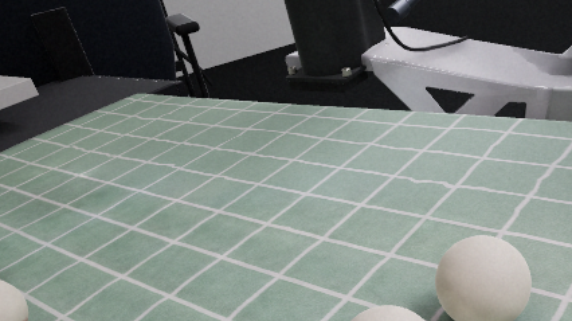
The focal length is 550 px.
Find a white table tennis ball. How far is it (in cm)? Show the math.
Position in the image: (474, 296)
Edge pixels: (448, 248), (516, 316)
Apparent span = √((516 − 448)² + (316 − 248)²) = 96 px
True span ≈ 3.9 cm
Distance = focal length × true span ÷ apparent span = 550 × 3.9 ÷ 96 = 22.3 cm
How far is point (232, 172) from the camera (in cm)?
43.7
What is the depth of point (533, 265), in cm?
27.2
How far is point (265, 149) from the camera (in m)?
0.466
